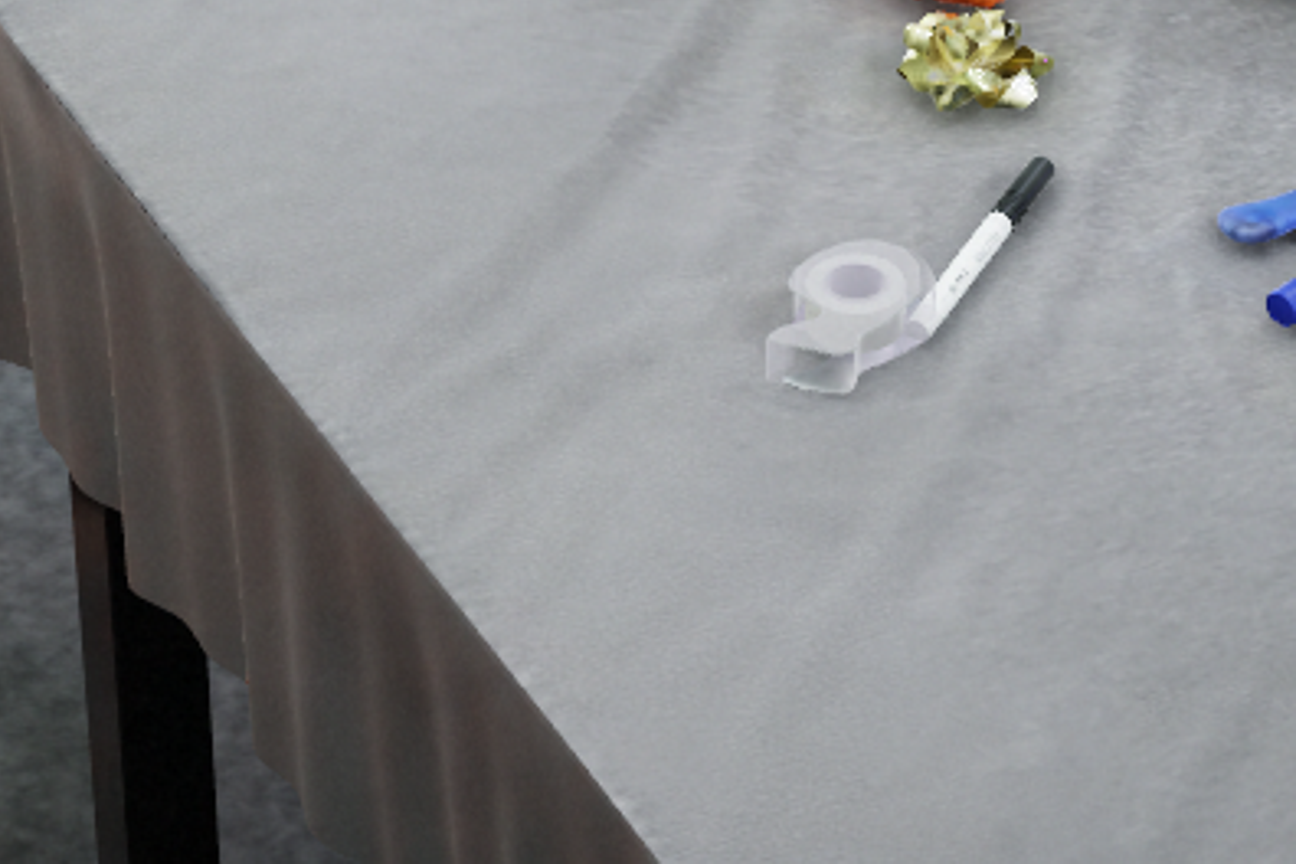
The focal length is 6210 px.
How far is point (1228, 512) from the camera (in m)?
2.432
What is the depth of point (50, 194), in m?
2.745
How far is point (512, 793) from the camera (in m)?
2.403
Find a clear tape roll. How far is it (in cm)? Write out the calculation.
Pixel: (885, 279)
Edges: (796, 315), (935, 315)
Size in the image = 935 - 796 = 139 px
Actual size ≈ 5.9 cm
Depth = focal length × actual size / size in the image = 6210 × 5.9 / 139 = 263.6 cm
